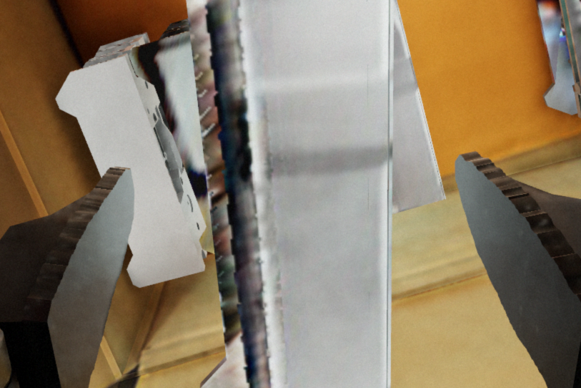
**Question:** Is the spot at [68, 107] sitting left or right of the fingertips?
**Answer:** left

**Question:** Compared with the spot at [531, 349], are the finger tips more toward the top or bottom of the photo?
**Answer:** top

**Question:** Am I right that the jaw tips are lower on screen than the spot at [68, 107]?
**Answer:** yes

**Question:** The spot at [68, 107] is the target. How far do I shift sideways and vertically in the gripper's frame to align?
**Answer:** left by 10.8 cm, down by 5.1 cm

